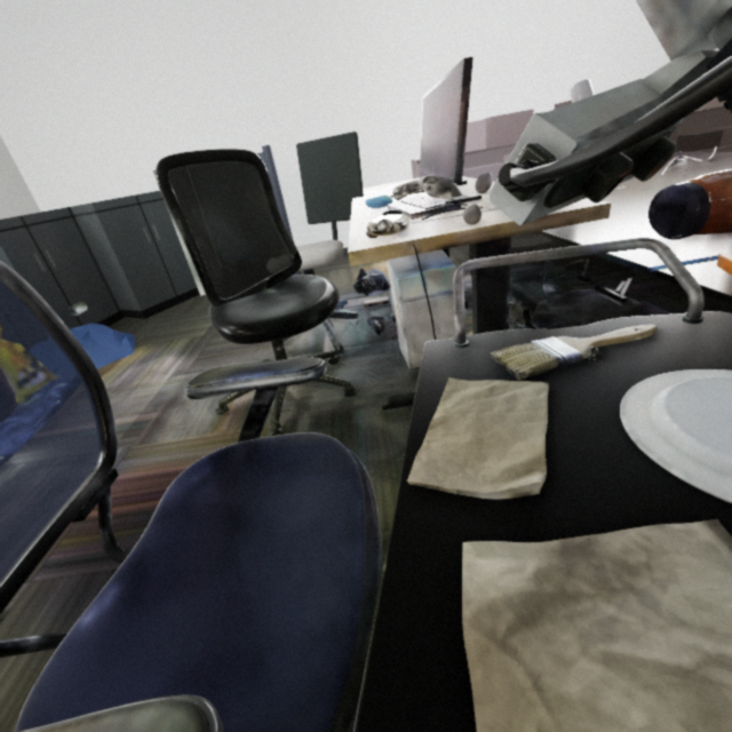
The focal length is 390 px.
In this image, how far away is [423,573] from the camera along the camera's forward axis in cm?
25.5

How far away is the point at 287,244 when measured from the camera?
1665mm

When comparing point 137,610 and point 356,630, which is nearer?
point 356,630

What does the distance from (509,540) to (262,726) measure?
1.008 feet

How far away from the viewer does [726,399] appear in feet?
1.09

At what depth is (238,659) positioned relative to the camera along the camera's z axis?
1.365 ft

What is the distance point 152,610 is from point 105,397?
42.3 cm

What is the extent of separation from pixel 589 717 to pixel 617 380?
31.4 cm

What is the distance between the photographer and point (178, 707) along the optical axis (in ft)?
0.90

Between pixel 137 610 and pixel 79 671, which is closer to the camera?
pixel 79 671

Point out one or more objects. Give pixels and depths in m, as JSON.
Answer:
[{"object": "paintbrush", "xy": [546, 359], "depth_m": 0.433}, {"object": "beige rectangular sheet", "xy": [511, 416], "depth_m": 0.371}, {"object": "computer screen", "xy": [454, 102], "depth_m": 1.348}]

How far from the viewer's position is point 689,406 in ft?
1.09

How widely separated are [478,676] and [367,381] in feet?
5.41

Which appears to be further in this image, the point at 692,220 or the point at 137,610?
the point at 692,220

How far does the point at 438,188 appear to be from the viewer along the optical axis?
1640 millimetres

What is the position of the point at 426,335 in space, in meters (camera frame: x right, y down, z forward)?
(0.282, -0.142, 1.810)

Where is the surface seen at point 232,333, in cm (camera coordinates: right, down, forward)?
(-47.4, -11.6, 136.9)

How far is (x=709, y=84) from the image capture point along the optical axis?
0.240 feet
